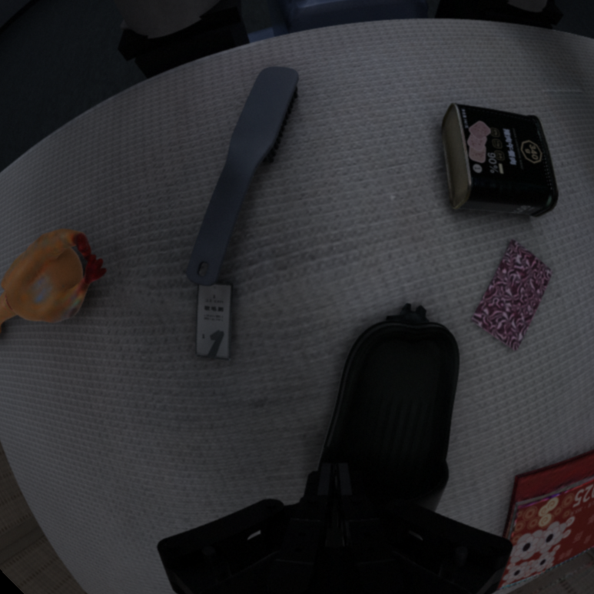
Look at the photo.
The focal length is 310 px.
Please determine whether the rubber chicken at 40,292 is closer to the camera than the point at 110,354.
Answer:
Yes.
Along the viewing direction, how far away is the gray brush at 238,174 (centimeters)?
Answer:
23.1 centimeters.
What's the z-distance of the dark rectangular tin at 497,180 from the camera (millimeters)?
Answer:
195 millimeters.
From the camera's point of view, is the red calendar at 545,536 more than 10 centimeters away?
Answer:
Yes.
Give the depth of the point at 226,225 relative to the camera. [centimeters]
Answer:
22.6 centimeters.
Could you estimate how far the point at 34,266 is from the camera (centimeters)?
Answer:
21.8 centimeters.
